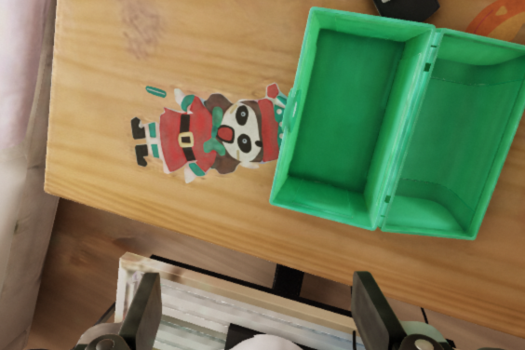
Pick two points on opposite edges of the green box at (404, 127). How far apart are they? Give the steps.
Physical size ≈ 15.9 cm
Endpoints: (286, 101), (508, 151)
Size in pixels = √((508 − 286)² + (151 − 101)²) = 228 px
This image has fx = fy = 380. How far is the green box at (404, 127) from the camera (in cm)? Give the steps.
Depth = focal length × physical size / size in pixels = 380 × 15.9 / 228 = 26.5 cm
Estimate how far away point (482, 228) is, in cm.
30.1
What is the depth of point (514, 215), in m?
0.294
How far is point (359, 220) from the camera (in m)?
0.268
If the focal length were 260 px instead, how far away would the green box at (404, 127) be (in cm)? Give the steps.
Depth = focal length × physical size / size in pixels = 260 × 15.9 / 228 = 18.1 cm
